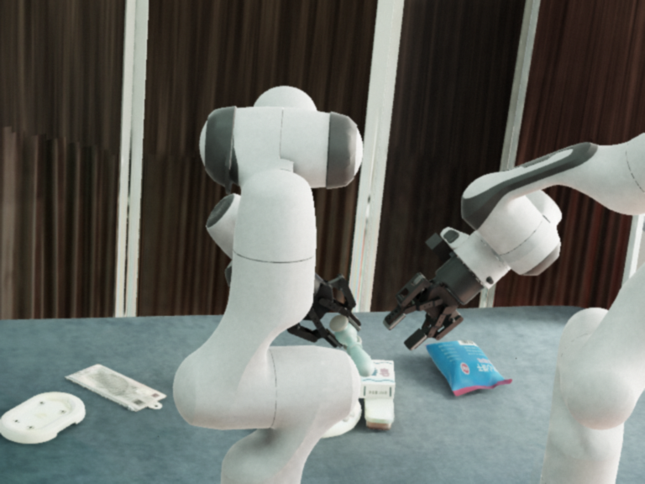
- How much distance separates the camera from the flat packet at <104, 381>? Reply in plain English.
- Maybe 9.0 feet.
- How much distance separates the camera from the mint-green toy hammer at <340, 323>? Reply in plain English.
- Maybe 8.5 feet.
- How much distance separates the camera from the blue snack bag at <453, 362>? Reply in plain English.
- Maybe 9.4 feet.
- How much distance separates the camera from the surface at <438, 321>? Reply in plain English.
- Maybe 8.4 feet.
- How much distance separates the camera from the surface at <382, 386>? Reply in plain English.
- Maybe 8.9 feet.
- How much distance separates the camera from the surface at <355, 388>? Reply in plain English.
- Maybe 6.7 feet.
- what depth is the surface at <422, 97> at
Reply in plain English.
- About 10.4 feet.
- Guess how far the surface at <409, 222> is from the lens. Reply in plain English.
- 10.7 feet from the camera.
